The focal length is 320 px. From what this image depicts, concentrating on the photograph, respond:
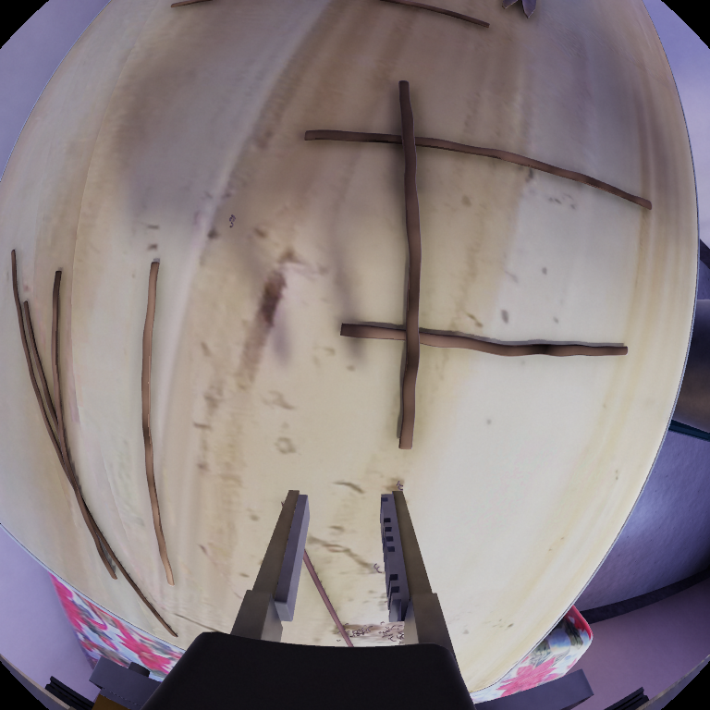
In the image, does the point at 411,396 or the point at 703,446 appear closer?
the point at 411,396

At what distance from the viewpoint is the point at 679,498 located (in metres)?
0.914

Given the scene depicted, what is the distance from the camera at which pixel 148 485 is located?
15.2cm

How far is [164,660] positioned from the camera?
230 mm

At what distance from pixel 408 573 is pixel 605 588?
189.4 cm

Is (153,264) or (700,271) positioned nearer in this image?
(153,264)

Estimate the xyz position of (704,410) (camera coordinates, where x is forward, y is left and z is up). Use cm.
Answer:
(19.0, -36.5, -5.7)

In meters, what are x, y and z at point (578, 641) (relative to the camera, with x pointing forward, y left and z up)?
(0.222, -0.284, -0.364)

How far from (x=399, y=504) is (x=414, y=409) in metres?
0.055

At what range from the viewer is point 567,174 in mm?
132

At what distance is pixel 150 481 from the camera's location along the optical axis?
151 millimetres

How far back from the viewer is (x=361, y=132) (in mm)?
133

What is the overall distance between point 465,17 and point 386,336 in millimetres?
225

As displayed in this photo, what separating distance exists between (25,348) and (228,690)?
0.860ft

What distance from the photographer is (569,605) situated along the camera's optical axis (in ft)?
0.544

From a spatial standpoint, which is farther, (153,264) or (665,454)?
(665,454)

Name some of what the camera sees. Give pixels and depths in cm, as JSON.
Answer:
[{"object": "long thin wooden stick", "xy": [522, 162], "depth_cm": 13.3}, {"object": "loose stick", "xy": [149, 322], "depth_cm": 14.2}]

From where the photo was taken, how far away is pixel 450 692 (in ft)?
0.042
